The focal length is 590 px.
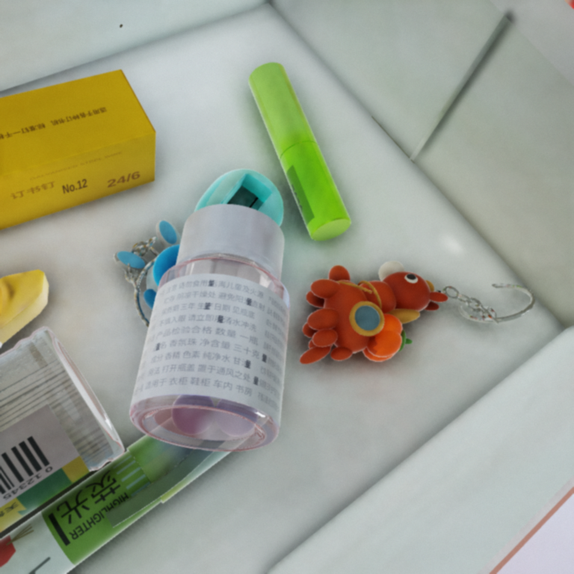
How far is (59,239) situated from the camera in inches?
8.18

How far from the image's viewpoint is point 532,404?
0.16 metres

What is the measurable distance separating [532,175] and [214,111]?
0.420ft

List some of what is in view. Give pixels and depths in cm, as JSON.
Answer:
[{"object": "clear bottle", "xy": [204, 315], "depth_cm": 14.8}, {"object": "small yellow box", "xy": [49, 153], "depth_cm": 18.7}, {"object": "green highlighter", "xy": [290, 140], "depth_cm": 22.9}]

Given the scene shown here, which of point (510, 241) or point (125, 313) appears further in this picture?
point (510, 241)

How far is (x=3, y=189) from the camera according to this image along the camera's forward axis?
0.19 m

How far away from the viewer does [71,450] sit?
0.15 meters

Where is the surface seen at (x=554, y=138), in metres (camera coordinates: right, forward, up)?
(0.090, 0.198, 0.050)

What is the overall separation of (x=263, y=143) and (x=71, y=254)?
0.296 ft

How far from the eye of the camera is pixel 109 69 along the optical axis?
243 mm

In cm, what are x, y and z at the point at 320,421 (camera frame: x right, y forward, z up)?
(1.1, 20.1, -4.6)

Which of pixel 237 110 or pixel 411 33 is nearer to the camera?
pixel 411 33

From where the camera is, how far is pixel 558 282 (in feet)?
0.75

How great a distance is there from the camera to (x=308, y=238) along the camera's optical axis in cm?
23.0

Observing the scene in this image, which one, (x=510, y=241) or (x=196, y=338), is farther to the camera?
(x=510, y=241)

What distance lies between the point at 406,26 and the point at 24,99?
141mm

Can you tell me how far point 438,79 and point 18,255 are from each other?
16.6cm

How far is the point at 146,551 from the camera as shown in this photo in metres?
0.17
